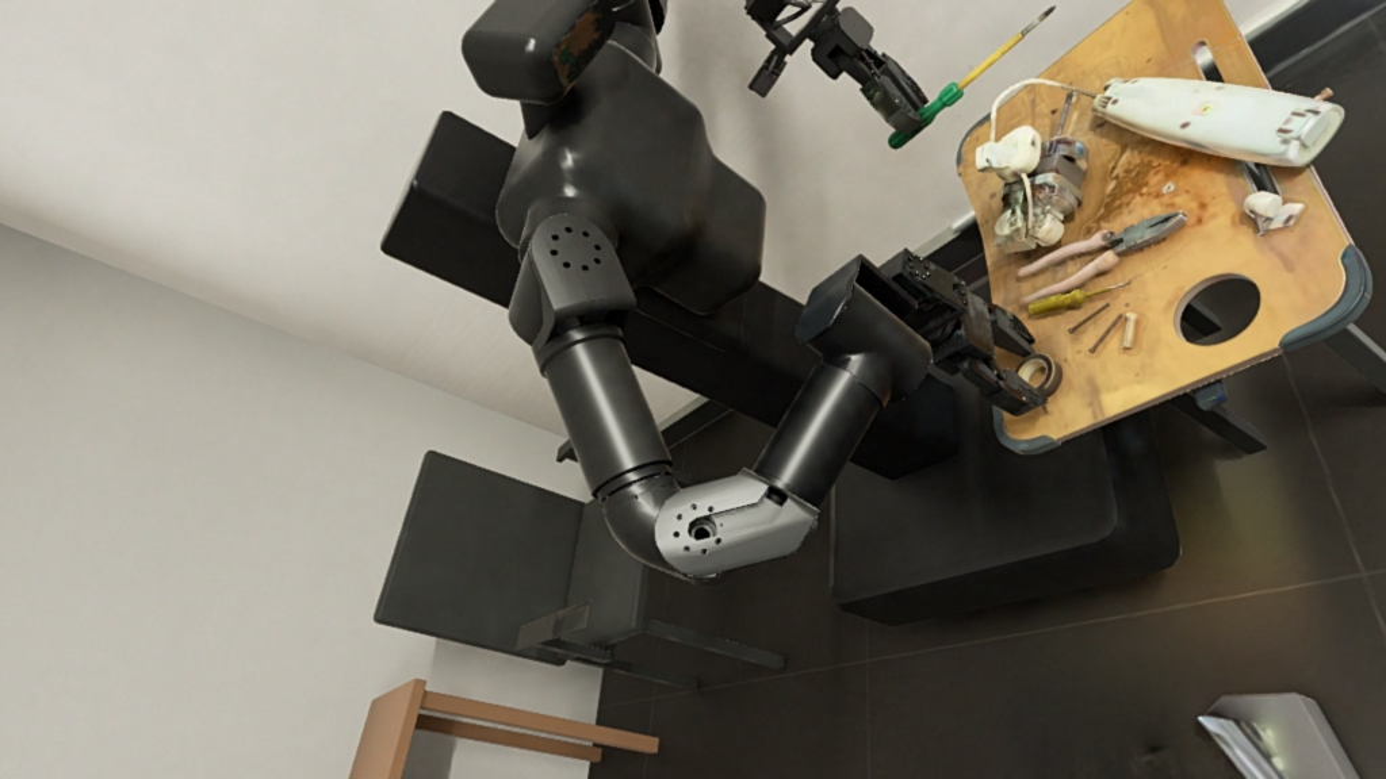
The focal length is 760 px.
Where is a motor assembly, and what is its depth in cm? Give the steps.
Pixel: (1029, 161)
Endpoints: (1025, 125), (1051, 244)
Size in pixels = sqrt((1051 - 1025)**2 + (244 - 125)**2) = 122 px
Real size ~ 15.4 cm
Distance = focal length * real size / size in pixels = 760 * 15.4 / 122 = 95.9 cm
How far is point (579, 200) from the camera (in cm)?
80.8
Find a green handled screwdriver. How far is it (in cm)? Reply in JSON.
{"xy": [895, 138], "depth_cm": 103.4}
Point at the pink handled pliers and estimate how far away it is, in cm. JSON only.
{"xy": [1130, 242], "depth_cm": 87.4}
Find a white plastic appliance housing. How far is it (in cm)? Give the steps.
Pixel: (1182, 118)
Endpoints: (1092, 113), (1338, 129)
Size in pixels = sqrt((1338 - 1092)**2 + (129 - 113)**2) = 247 px
Real size ~ 28.4 cm
Distance = focal length * real size / size in pixels = 760 * 28.4 / 247 = 87.4 cm
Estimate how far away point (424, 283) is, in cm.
224.3
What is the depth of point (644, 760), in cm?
224.8
